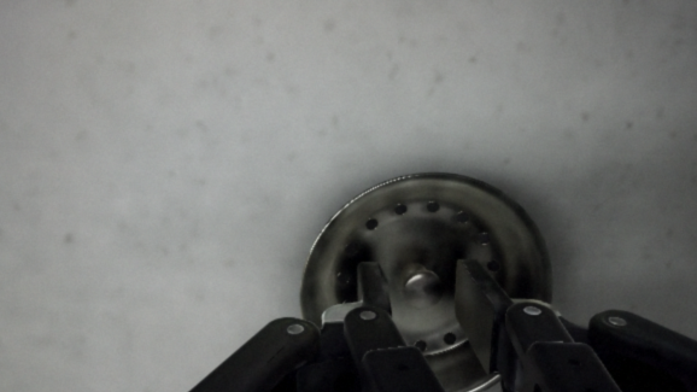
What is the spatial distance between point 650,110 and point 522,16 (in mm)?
56

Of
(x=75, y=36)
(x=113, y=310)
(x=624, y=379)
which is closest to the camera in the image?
(x=624, y=379)

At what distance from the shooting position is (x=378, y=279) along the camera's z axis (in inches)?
5.99

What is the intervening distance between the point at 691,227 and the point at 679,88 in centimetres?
5.2

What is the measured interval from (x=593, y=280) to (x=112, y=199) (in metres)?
0.178

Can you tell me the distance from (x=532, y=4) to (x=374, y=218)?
0.285ft

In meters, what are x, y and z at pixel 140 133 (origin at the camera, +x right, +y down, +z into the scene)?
(-0.070, -0.021, 0.166)

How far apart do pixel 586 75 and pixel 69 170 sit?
0.179 m

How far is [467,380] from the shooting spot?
173mm

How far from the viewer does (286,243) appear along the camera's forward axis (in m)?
0.178

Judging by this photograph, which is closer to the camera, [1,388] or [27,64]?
[27,64]

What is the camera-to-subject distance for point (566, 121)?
0.173 metres

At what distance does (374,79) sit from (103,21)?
0.089 metres

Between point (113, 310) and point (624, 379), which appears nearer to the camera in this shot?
point (624, 379)

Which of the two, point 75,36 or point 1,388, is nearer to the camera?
point 75,36

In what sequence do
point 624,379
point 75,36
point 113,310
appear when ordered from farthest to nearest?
point 113,310 > point 75,36 > point 624,379

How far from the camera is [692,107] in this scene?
0.174 m

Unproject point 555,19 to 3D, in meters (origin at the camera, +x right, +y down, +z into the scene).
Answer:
(0.068, -0.058, 0.164)

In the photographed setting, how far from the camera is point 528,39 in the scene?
16.5cm

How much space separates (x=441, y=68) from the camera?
166 mm

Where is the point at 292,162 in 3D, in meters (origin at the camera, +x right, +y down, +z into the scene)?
(-0.019, -0.012, 0.171)

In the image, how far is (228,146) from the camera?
169 millimetres

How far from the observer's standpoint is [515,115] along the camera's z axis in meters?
0.171
